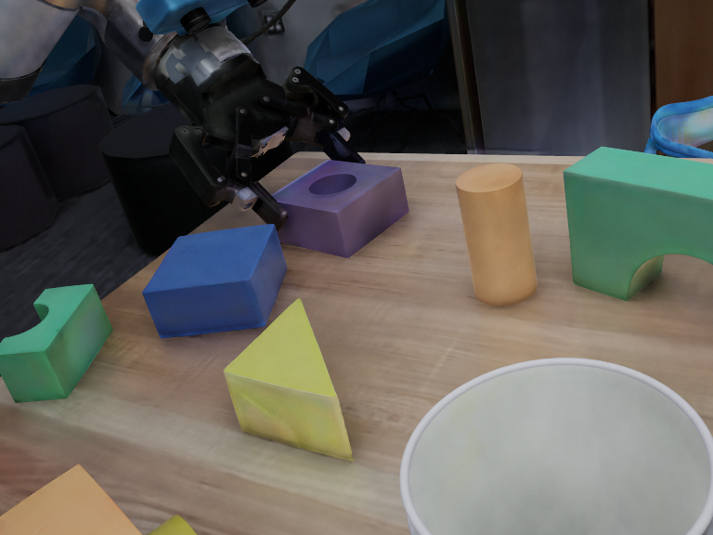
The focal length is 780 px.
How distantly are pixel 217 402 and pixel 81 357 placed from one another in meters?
0.12

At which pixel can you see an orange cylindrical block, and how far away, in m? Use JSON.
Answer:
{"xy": [480, 187], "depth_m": 0.440}

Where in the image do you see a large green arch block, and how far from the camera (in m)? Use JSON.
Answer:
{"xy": [674, 202], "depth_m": 0.392}

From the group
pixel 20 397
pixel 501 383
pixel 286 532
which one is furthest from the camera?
pixel 20 397

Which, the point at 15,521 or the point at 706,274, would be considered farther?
the point at 706,274

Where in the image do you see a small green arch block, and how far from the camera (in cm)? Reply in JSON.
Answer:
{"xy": [69, 341], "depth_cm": 49.4}

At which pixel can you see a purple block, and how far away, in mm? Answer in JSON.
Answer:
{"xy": [338, 200], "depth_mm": 565}

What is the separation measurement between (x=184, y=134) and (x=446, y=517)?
1.385 ft

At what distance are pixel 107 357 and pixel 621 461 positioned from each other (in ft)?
1.24

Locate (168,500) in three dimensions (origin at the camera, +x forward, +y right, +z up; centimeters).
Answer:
(38.8, -9.3, -11.6)

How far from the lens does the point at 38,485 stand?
420 millimetres

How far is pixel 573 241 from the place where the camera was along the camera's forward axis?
1.500 ft

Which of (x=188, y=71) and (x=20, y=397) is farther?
(x=188, y=71)

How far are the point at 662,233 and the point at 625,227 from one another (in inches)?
0.86

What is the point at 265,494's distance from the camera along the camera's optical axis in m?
0.38

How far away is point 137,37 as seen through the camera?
60.1 cm

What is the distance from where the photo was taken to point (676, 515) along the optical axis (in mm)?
215

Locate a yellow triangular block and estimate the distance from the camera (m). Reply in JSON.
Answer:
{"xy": [284, 362], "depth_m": 0.400}

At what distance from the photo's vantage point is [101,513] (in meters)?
0.28

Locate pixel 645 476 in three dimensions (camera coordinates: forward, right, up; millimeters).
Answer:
(225, 83, -60)

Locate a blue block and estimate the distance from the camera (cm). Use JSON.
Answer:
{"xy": [217, 262], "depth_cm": 51.7}

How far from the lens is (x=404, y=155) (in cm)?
71.1

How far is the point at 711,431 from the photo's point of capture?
35.0 cm
